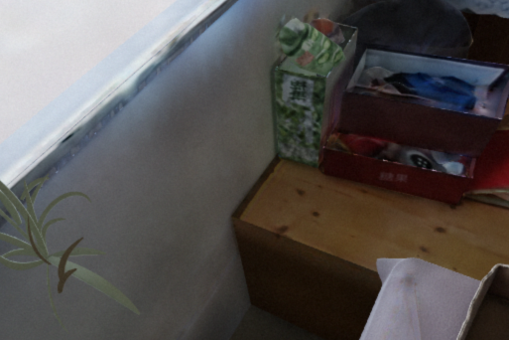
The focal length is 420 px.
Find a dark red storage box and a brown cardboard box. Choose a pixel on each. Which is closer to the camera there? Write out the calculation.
Dark red storage box: pixel (380, 137), depth ≈ 94.2 cm
Brown cardboard box: pixel (498, 319), depth ≈ 49.2 cm
Depths: 49.2 < 94.2
Answer: brown cardboard box
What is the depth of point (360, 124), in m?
0.94
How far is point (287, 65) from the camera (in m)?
0.92
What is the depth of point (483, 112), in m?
0.86
